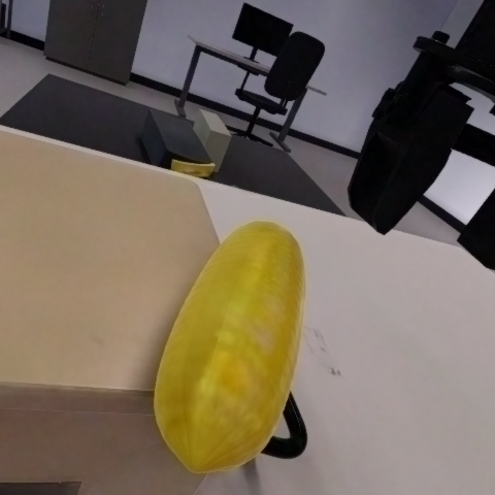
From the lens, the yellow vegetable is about eight centimetres away.
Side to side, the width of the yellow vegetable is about three centimetres.
